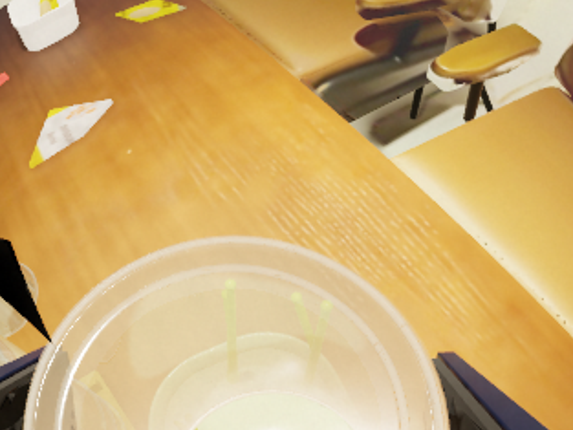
the white plastic bin at (x=54, y=22) distance from viewpoint: 74 cm
the surface at (x=37, y=11) distance from viewpoint: 81 cm
the surface at (x=63, y=141) distance from viewpoint: 62 cm
the surface at (x=46, y=150) distance from viewpoint: 61 cm
the surface at (x=478, y=407) distance from viewpoint: 7 cm
the surface at (x=453, y=407) distance from viewpoint: 8 cm
estimated depth of the surface at (x=10, y=416): 7 cm
the surface at (x=151, y=4) distance from lens: 81 cm
